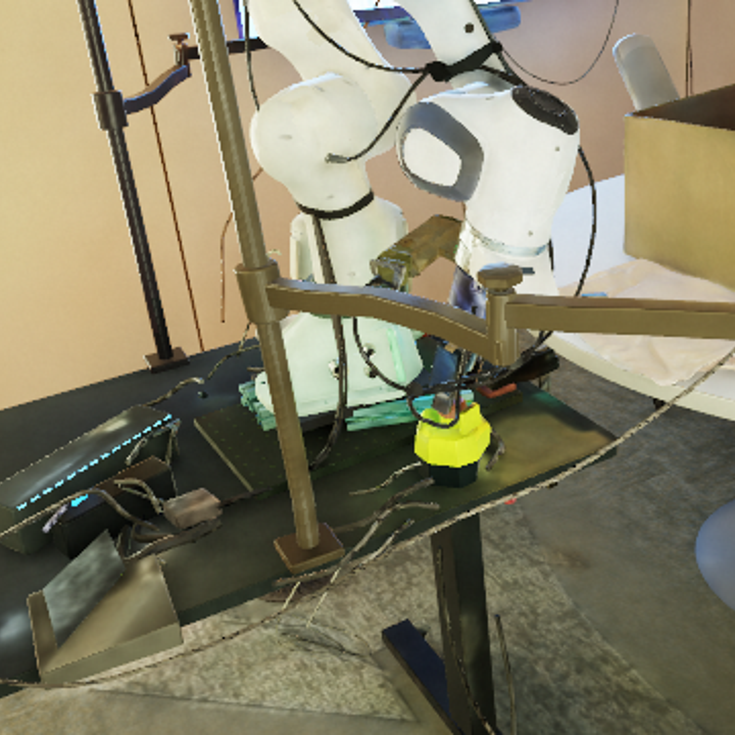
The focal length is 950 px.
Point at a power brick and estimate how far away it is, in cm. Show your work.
Location: (186, 505)
Edges: (166, 518), (216, 499)
Size in pixels = sqrt((216 - 166)^2 + (518 - 499)^2) = 53 px
True size ≈ 5.9 cm
Distance from the camera = focal length * true size / size in pixels = 950 * 5.9 / 53 = 105.8 cm
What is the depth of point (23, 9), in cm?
229.4
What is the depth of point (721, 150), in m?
1.503
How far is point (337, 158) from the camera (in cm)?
104.6
